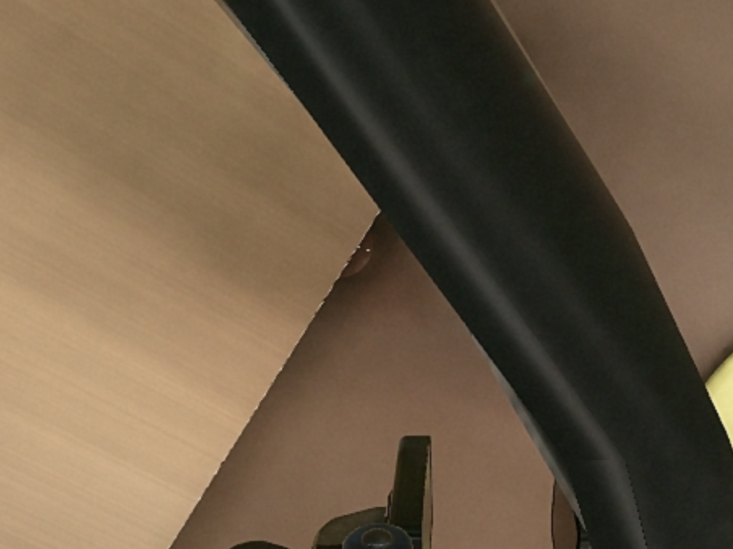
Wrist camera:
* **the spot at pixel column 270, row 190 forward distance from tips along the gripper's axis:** 4.6cm
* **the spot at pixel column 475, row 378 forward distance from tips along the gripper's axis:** 6.4cm
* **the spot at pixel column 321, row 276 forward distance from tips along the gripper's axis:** 4.8cm
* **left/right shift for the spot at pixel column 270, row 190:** 5.3cm to the left
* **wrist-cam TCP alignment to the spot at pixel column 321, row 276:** 4.2cm to the left, 2.9cm up
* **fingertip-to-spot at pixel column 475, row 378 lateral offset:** 0.2cm to the left
